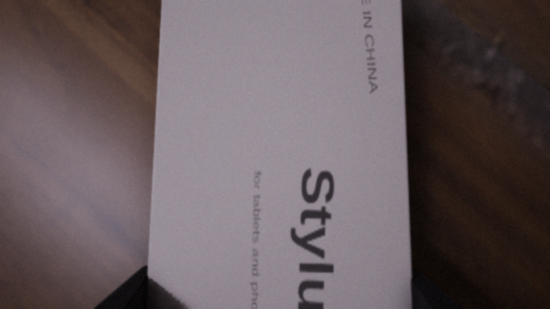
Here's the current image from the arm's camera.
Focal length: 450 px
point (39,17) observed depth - 157 mm
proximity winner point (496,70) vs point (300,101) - point (300,101)
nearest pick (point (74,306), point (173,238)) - point (173,238)
